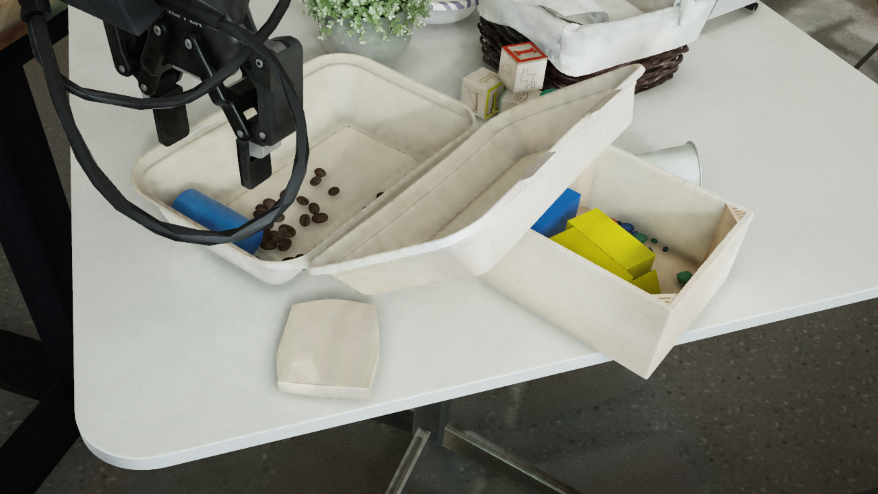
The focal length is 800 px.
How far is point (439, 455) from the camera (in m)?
1.30
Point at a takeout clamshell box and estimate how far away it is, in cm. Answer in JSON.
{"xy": [499, 190], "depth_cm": 52.8}
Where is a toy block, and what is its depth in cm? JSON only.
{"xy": [516, 74], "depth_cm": 67.1}
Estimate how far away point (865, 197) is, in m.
0.66
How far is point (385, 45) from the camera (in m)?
0.72
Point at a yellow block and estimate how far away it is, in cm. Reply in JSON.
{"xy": [606, 239], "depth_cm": 54.4}
